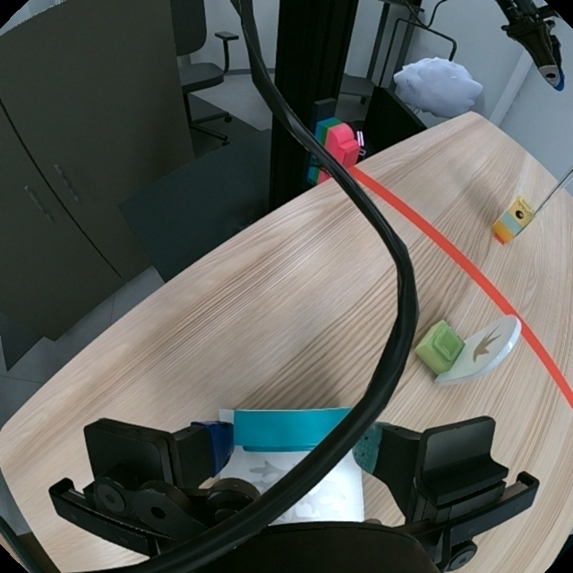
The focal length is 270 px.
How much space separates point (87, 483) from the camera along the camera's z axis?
0.131 metres

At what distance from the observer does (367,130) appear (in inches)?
56.01

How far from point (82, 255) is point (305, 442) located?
0.938 meters

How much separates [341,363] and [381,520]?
0.137m

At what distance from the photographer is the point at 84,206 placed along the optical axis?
1.990 feet

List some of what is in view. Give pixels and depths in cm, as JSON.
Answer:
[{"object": "small maple leaf card", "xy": [460, 354], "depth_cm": 18.2}]

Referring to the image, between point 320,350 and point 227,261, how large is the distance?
0.363ft

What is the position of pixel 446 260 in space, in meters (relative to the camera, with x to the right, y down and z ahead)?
(0.173, -0.029, 0.251)

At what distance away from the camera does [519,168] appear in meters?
0.400

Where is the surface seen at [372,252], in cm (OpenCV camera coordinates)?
(8.3, -3.3, 24.7)

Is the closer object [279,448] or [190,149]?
[279,448]

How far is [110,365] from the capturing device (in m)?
0.181

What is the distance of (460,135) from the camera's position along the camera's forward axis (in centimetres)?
41.2

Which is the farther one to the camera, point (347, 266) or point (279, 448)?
point (347, 266)

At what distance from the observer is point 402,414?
17.9 centimetres

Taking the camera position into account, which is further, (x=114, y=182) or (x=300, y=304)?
(x=114, y=182)

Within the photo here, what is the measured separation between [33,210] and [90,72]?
1.297 feet

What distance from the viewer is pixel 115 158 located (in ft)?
1.902
